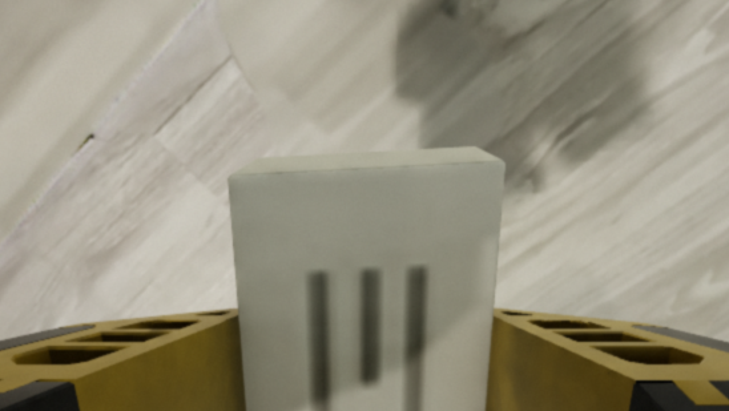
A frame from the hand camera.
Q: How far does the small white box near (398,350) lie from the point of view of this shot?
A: 8.9 cm
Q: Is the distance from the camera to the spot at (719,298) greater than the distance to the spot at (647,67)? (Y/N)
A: Y
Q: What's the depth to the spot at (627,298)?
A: 37.2 cm
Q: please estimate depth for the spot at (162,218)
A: 35.4 cm
